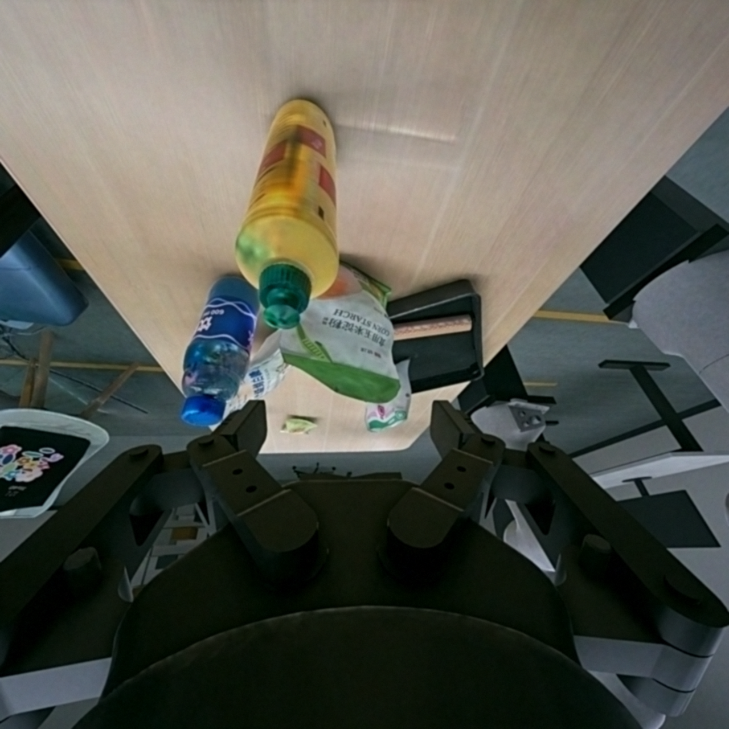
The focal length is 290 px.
From the viewpoint of this photo, the blue bottle @ column 225, row 322 is 13.9 inches away.
The z-distance from the camera to the wooden rolling pin @ column 412, row 330 is 19.2 inches.
The camera is separated from the yellow bottle @ column 273, row 228 by 5.9 inches.
The surface at column 369, row 441 is at a depth of 42.0 inches.
From the lens, the surface at column 562, row 27 is about 8.9 inches away.
The distance between the lens and the surface at column 482, row 514 is 3.5 inches.
